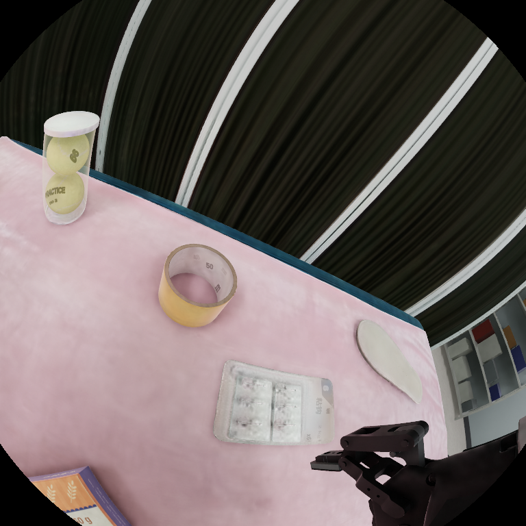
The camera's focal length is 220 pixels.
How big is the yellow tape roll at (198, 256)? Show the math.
Real span ≈ 8.0 cm
Opposite edges: (165, 261), (223, 308)
Span in the image = sqrt((223 - 165)^2 + (308 - 261)^2) = 75 px
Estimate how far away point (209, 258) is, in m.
0.272
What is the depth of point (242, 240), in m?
0.394
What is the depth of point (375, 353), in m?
0.363
